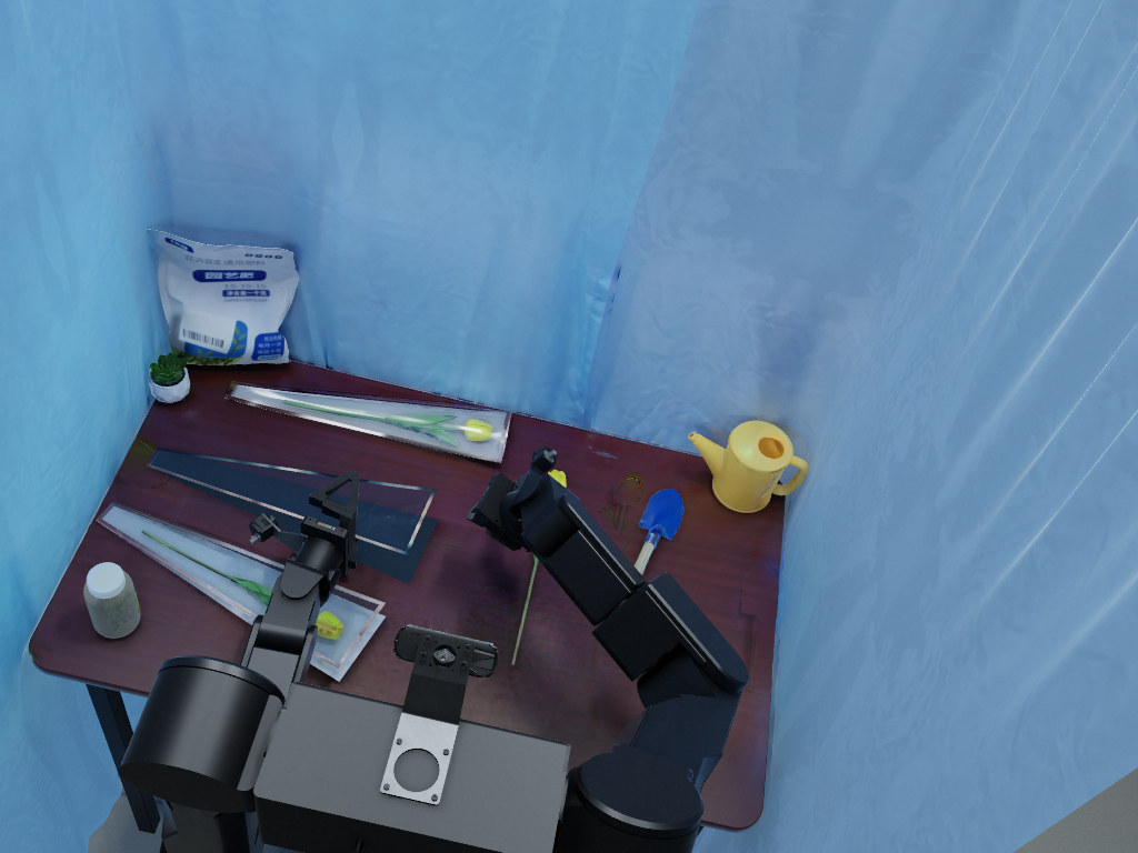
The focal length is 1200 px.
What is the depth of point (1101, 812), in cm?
249.3
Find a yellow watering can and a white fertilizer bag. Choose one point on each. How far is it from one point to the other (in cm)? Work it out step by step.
Yellow watering can: at (755, 471), depth ≈ 181.1 cm
White fertilizer bag: at (240, 291), depth ≈ 185.6 cm
Offset in the image plane ≈ 83.8 cm
Depth offset = 185.6 - 181.1 = 4.5 cm
Total distance = sqrt(offset in the image plane^2 + depth offset^2) = sqrt(83.8^2 + 4.5^2) = 83.9 cm
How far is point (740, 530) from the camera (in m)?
1.88
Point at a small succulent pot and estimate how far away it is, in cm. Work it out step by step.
Position in the image: (173, 370)
Edge pixels: (169, 353), (169, 403)
Apparent size = 403 - 353 = 50 px
True size ≈ 7.7 cm
Depth = focal length * true size / apparent size = 1200 * 7.7 / 50 = 184.8 cm
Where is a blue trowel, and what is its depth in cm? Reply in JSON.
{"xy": [656, 521], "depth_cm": 186.0}
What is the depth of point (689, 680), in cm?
139.8
